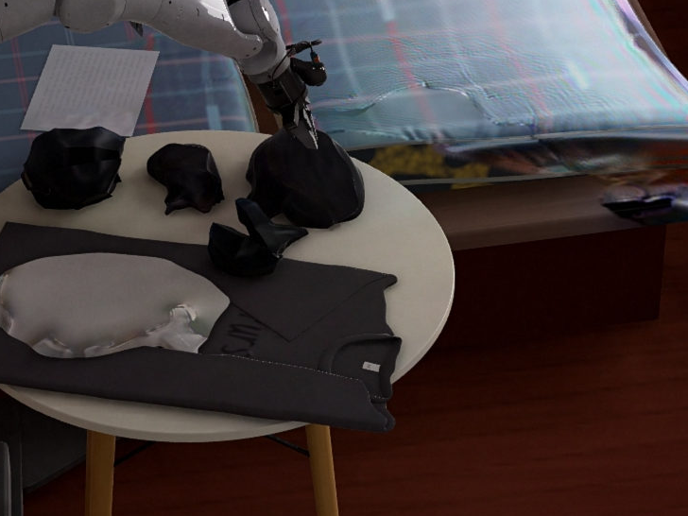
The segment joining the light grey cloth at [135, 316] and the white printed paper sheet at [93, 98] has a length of 1.0 meters.
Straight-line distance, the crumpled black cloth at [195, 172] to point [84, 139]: 0.2 meters.
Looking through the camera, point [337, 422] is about 4.1 meters away.
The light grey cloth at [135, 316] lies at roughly 4.2 meters from the camera.
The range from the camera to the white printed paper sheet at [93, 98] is 5.1 meters.
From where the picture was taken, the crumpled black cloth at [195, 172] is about 4.5 meters away.
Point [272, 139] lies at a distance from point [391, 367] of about 0.6 meters.
